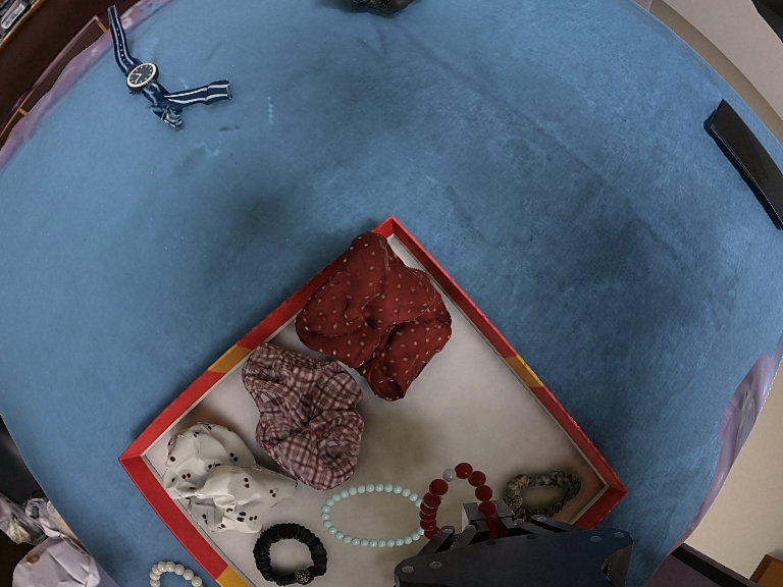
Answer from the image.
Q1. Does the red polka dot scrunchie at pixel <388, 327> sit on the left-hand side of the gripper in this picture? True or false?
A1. true

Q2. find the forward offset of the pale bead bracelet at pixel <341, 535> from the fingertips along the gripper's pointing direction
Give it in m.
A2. Estimated 0.069 metres.

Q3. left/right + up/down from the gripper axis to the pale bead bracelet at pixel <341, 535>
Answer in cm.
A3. Go 8.3 centimetres left and 4.8 centimetres down.

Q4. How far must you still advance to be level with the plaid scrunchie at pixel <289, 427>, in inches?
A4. About 2.1 inches.

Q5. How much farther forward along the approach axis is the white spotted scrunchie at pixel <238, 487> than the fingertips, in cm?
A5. It's 2.6 centimetres.

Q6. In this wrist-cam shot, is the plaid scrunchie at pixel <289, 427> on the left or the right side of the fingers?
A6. Confirmed: left.

